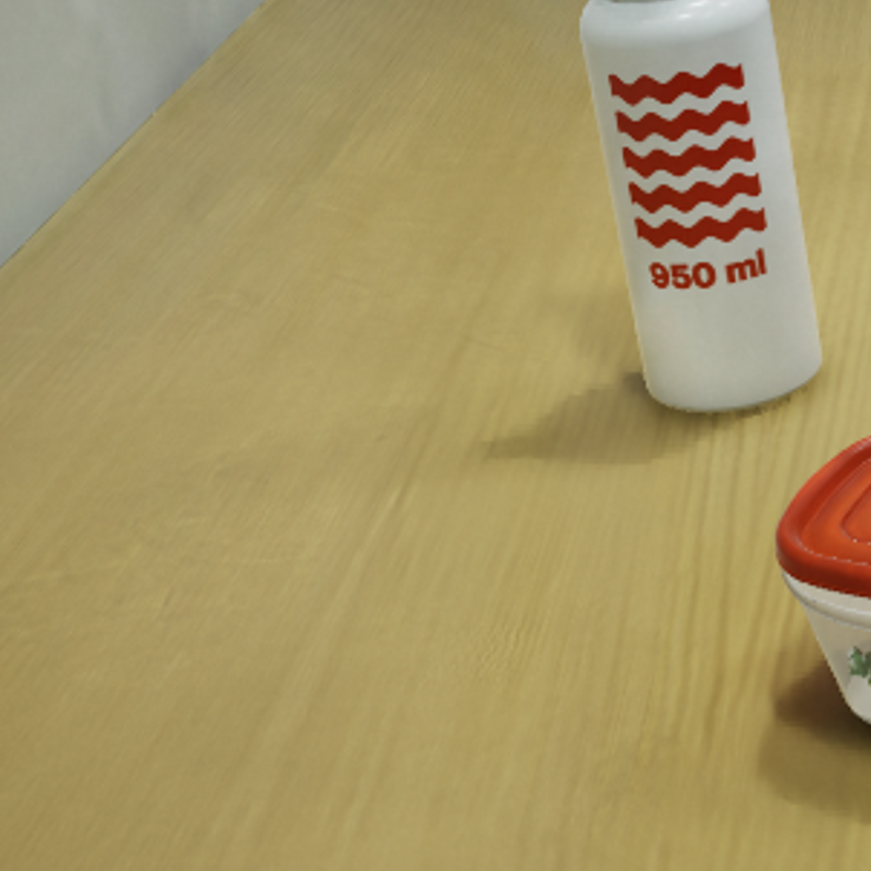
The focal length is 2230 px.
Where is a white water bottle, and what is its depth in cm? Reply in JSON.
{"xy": [710, 278], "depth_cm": 106.9}
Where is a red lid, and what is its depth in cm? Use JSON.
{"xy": [858, 535], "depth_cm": 81.4}
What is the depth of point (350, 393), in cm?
119.7
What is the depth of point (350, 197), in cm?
149.4
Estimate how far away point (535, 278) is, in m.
1.31
